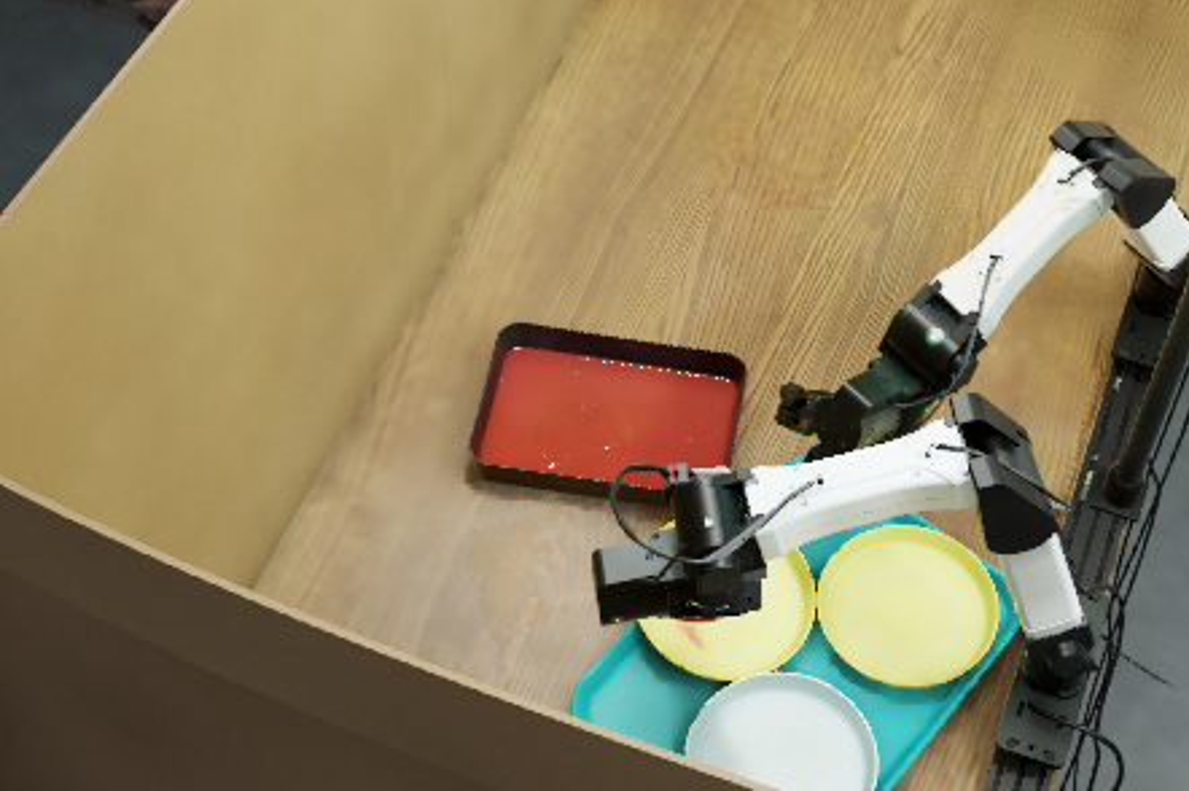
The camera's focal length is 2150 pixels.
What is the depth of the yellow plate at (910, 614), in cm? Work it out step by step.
Physical span ≈ 18.2 cm
Edges: (817, 606), (998, 606)
Span in pixels = 998 - 817 = 181 px
Depth = focal length * physical span / span in pixels = 2150 * 18.2 / 181 = 216.2 cm
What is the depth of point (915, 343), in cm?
198.2
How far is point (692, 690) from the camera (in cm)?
209.4
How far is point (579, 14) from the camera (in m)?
2.634
